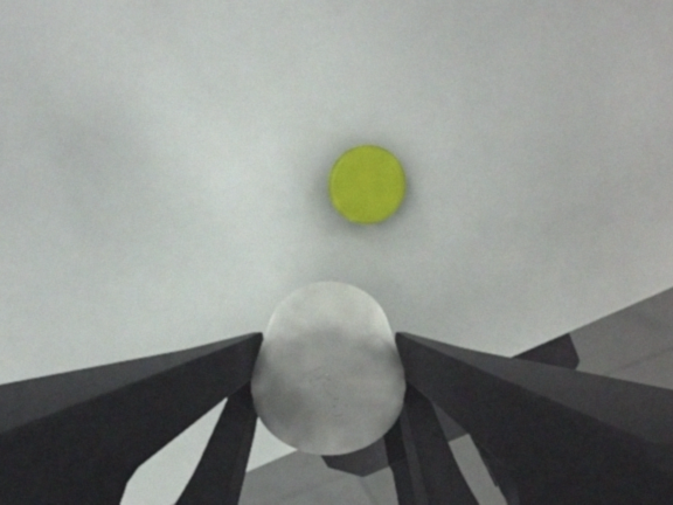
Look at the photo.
Prompt: Work out how far point (660, 89) is from the camera's viewpoint. (Unit: meters)
Response: 0.134

Prompt: Work out how far point (94, 133) is from the camera's viewpoint. (Unit: meters)
Response: 0.138

Prompt: Work out how far point (150, 337) is from the camera's viewpoint. (Unit: meters)
Response: 0.158

Prompt: Work out how far point (476, 6) is from the camera's viewpoint. (Unit: meters)
Response: 0.128

Prompt: Work out how far point (583, 292) is from the camera's viewpoint. (Unit: meters)
Response: 0.153

